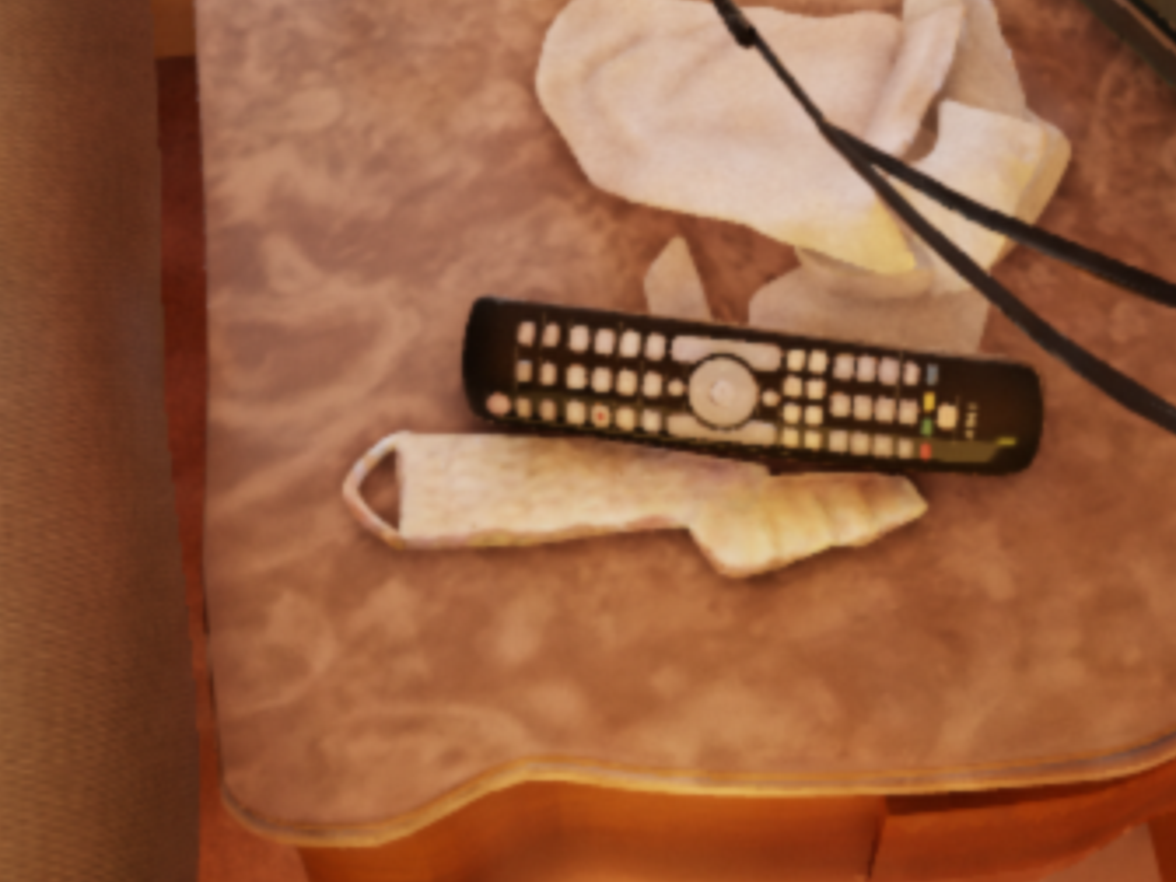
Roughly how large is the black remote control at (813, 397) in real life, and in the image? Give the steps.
Actual span ≈ 21.8 cm
Endpoints: (462, 355), (1042, 425)
Apparent span = sqrt((1042 - 462)^2 + (425 - 355)^2) = 584 px
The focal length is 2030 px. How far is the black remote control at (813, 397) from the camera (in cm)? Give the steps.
Depth = focal length * actual span / apparent span = 2030 * 21.8 / 584 = 75.8 cm
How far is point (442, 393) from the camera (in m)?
0.79
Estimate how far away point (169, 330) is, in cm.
143.7
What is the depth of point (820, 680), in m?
0.73
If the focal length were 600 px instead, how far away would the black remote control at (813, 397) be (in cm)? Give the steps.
Depth = focal length * actual span / apparent span = 600 * 21.8 / 584 = 22.4 cm
